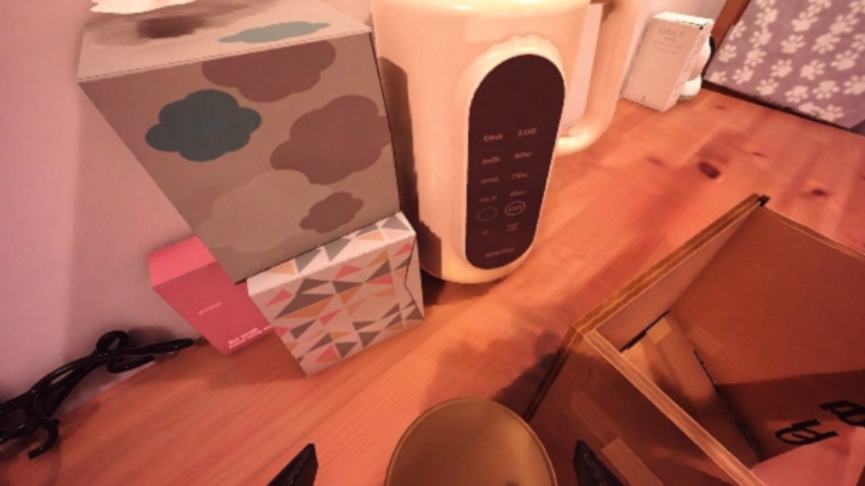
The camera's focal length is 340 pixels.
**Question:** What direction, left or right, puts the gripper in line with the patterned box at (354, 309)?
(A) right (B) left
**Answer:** (B) left

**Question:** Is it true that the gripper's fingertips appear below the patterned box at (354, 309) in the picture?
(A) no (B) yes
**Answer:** (B) yes

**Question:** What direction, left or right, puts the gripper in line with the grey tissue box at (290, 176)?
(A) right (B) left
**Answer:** (B) left

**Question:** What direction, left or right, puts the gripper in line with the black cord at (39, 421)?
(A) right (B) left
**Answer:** (B) left

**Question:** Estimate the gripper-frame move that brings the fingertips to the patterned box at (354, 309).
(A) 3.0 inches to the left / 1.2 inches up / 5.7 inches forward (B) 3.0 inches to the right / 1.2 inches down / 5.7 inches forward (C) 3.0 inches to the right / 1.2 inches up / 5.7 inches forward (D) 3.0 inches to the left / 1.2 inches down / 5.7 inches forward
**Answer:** (D) 3.0 inches to the left / 1.2 inches down / 5.7 inches forward

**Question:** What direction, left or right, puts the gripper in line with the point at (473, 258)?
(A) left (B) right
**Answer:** (B) right

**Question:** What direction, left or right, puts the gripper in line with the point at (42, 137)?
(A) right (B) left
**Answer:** (B) left

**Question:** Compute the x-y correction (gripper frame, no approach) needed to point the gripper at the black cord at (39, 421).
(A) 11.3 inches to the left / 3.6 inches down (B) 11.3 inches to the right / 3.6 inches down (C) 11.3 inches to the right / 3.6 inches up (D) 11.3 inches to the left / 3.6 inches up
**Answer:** (A) 11.3 inches to the left / 3.6 inches down

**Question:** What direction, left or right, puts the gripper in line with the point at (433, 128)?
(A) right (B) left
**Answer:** (B) left

